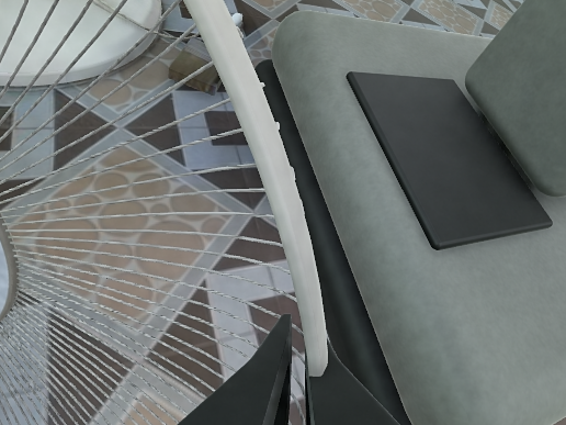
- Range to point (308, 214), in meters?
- Seen from the camera, point (308, 214) lies at a depth of 0.381 meters.
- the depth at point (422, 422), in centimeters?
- From where the picture was taken, point (422, 422) is about 25.4 centimeters away.
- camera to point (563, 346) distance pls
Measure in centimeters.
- The estimated depth of point (563, 346) from the camera is 26.2 centimeters.
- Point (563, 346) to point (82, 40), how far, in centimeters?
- Straight-line distance, point (563, 346) to point (82, 40): 64.2 centimeters.
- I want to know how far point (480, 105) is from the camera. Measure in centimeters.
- The range from the camera to point (480, 105) is 36.0 centimeters.
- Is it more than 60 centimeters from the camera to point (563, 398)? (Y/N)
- N.
